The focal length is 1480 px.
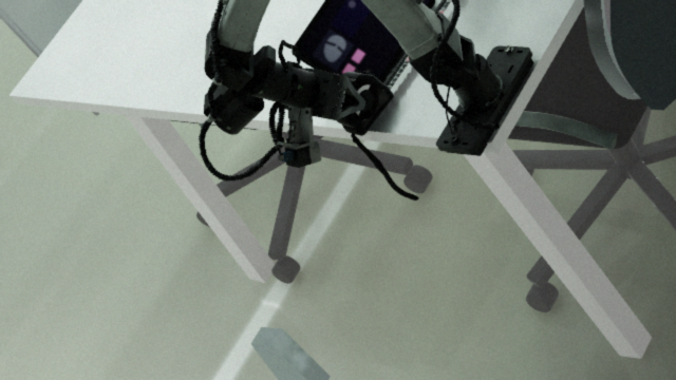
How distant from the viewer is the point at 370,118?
2269 millimetres

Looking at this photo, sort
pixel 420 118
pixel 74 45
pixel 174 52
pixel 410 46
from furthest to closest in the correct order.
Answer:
pixel 74 45 → pixel 174 52 → pixel 420 118 → pixel 410 46

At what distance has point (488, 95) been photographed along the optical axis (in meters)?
2.135

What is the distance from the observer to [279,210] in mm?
3304

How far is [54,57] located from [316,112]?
3.108 ft

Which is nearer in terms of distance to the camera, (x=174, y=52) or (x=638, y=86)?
(x=638, y=86)

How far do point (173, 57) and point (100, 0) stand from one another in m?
0.364

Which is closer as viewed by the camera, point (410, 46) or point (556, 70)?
point (410, 46)

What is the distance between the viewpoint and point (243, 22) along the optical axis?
2.038 m

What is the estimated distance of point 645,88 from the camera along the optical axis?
232.9cm

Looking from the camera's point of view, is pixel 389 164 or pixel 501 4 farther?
pixel 389 164

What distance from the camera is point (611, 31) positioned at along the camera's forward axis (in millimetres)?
2252

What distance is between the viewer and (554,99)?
2.516 meters

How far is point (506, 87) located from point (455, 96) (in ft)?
0.350

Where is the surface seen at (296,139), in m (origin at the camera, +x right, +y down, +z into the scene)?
(-0.062, -0.074, 2.192)

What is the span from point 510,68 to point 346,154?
1.149m

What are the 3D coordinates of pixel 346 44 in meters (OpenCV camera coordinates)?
(0.014, -0.230, 2.349)

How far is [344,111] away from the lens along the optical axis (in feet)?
7.227

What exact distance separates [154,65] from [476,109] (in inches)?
31.55

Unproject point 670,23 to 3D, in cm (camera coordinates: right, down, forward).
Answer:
(51.8, -25.9, 231.0)

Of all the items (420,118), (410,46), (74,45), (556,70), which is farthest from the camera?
(74,45)

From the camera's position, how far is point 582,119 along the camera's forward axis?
2.453 meters

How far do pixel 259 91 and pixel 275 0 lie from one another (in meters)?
0.598
